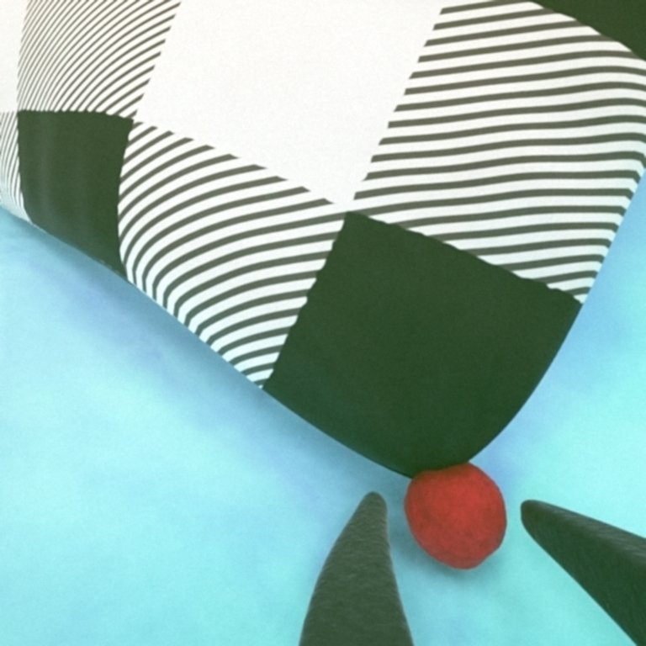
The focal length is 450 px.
proximity winner the point at x=542, y=176 vs the point at x=581, y=479 ... the point at x=542, y=176
the point at x=69, y=531 vs the point at x=59, y=103 nearer ... the point at x=69, y=531
the point at x=618, y=259 depth from viewpoint ... 21.1cm
the point at x=262, y=166 depth value ... 12.1cm
the point at x=198, y=76 depth value ... 12.8cm
